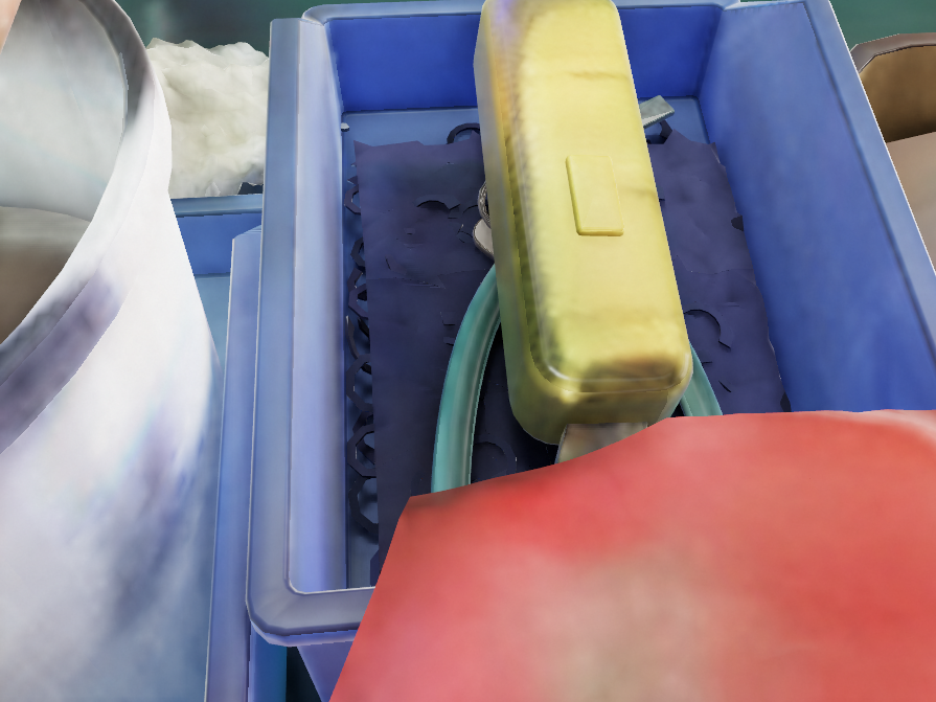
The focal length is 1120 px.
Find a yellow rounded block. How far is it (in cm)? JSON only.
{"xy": [570, 250], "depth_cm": 24.6}
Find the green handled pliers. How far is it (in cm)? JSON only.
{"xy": [444, 472], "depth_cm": 24.3}
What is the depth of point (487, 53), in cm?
28.1
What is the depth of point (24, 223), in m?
0.240
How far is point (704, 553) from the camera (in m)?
0.138
